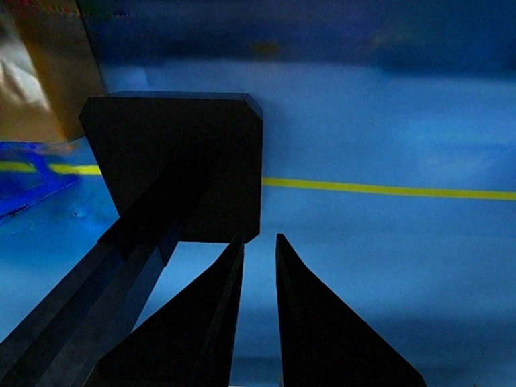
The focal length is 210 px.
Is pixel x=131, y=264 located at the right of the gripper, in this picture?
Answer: No
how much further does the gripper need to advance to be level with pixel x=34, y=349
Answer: Looks like 50mm.
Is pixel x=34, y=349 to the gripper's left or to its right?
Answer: For pixel x=34, y=349, it's left.
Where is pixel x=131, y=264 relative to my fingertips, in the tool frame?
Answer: Go 268mm to the left, 265mm down and 198mm forward.
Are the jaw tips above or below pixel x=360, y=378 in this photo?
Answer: The jaw tips appear above pixel x=360, y=378 in the photo.
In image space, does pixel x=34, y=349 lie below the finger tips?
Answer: Yes.
